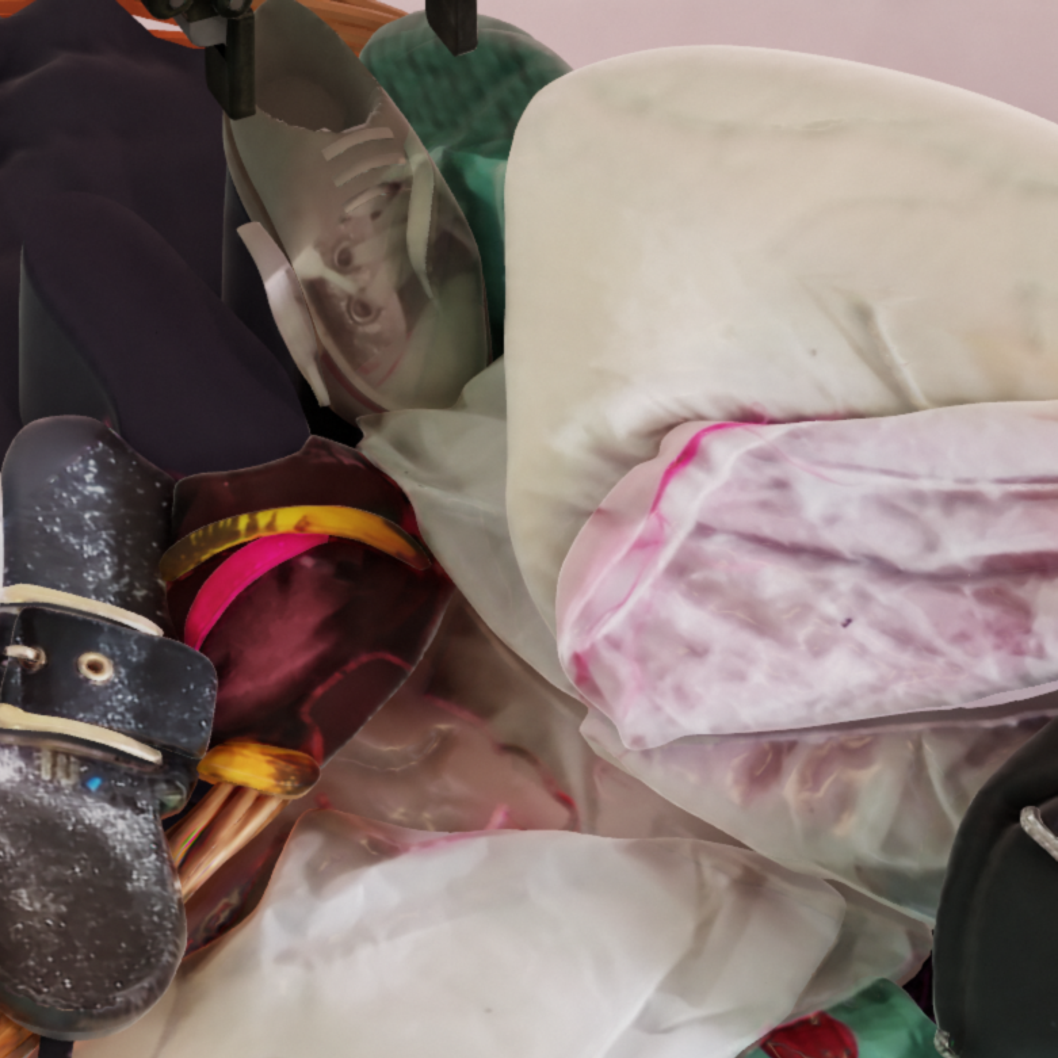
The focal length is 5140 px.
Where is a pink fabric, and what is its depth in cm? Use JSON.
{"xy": [718, 612], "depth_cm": 138.0}
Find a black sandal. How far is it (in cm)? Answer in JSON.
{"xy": [58, 782], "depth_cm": 138.6}
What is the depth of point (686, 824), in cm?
147.2
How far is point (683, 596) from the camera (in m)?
1.380
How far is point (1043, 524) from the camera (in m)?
1.372
